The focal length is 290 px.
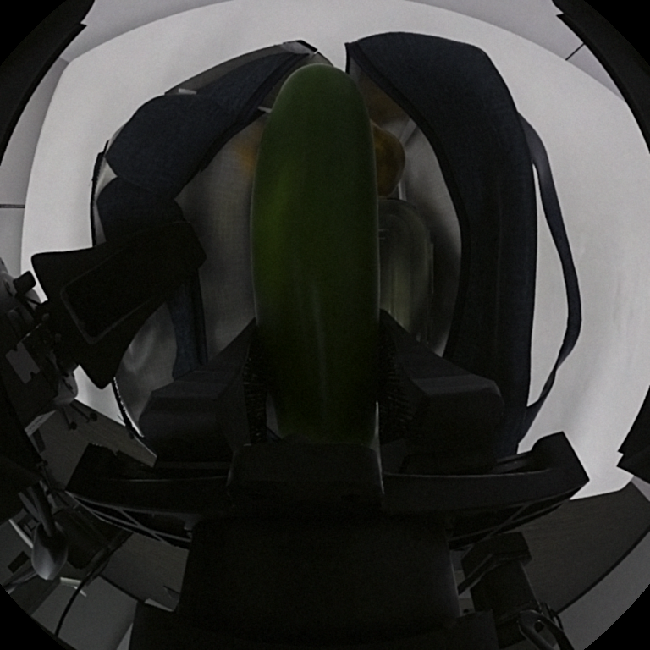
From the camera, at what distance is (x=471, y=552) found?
32.2cm

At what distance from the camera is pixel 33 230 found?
27.7 cm

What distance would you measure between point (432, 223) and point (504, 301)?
14.6cm

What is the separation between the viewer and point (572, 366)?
23.6 centimetres

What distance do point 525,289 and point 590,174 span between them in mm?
297

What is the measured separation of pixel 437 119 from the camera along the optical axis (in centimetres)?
9.4

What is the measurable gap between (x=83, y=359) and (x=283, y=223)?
80 millimetres

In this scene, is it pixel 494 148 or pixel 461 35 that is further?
pixel 461 35

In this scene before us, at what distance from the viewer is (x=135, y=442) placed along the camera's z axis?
1.313 m

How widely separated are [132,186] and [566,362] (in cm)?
39.4

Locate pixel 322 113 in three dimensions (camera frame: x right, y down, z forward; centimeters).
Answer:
(-0.1, -6.4, 7.1)

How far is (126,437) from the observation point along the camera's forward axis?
1.319 metres

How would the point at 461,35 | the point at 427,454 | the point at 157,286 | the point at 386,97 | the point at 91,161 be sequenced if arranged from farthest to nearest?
the point at 91,161, the point at 461,35, the point at 386,97, the point at 157,286, the point at 427,454

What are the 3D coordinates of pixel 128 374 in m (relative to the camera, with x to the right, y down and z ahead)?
(-0.091, 0.023, 0.110)

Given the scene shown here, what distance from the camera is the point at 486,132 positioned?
7.3 centimetres

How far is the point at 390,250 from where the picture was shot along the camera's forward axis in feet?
0.564

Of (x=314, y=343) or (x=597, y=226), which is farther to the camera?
(x=597, y=226)

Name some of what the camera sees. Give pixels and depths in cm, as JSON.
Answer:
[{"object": "green cucumber", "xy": [326, 336], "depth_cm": 8.2}]
